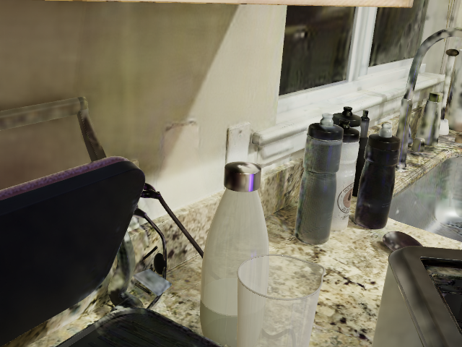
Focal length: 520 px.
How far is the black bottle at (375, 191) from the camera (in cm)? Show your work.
Actual size ~ 17.8 cm
Opposite edges: (369, 229), (382, 149)
Apparent size = sqrt((382 - 369)**2 + (229 - 149)**2) = 81 px
Depth = focal length * actual size / apparent size = 520 * 17.8 / 81 = 114.3 cm
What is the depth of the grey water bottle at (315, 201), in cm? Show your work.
Actual size ~ 21.2 cm
Opposite edges: (310, 244), (324, 141)
Apparent size = sqrt((324 - 310)**2 + (244 - 141)**2) = 104 px
Depth = focal length * actual size / apparent size = 520 * 21.2 / 104 = 106.0 cm
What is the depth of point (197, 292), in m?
0.869
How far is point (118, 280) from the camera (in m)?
0.701
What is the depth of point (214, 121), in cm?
95.5
